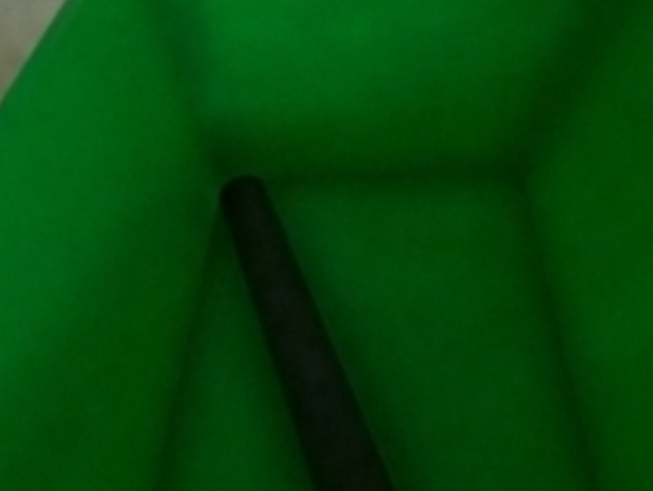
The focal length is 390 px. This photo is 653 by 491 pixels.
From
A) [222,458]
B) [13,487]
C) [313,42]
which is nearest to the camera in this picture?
[13,487]

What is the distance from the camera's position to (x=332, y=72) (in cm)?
11.2

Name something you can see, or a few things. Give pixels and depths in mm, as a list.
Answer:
- thick cylindrical rod (280, 291): 94 mm

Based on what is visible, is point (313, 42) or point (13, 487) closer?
point (13, 487)

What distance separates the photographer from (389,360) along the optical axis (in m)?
0.101

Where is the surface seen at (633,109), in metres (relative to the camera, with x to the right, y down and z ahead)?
(0.052, -0.022, 0.096)

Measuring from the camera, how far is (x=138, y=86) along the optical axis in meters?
0.082

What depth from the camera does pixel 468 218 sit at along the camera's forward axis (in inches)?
5.04

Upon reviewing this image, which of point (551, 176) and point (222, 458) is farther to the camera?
point (551, 176)

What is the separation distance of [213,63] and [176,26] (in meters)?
0.013

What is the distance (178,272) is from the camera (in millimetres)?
98

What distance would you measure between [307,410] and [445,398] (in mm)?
35

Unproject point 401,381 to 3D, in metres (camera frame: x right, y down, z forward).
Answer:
(0.015, 0.034, 0.098)

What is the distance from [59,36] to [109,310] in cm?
4.5

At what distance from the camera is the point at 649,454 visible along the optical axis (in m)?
0.077

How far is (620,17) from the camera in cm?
10.3

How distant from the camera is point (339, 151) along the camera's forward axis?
13.2 centimetres
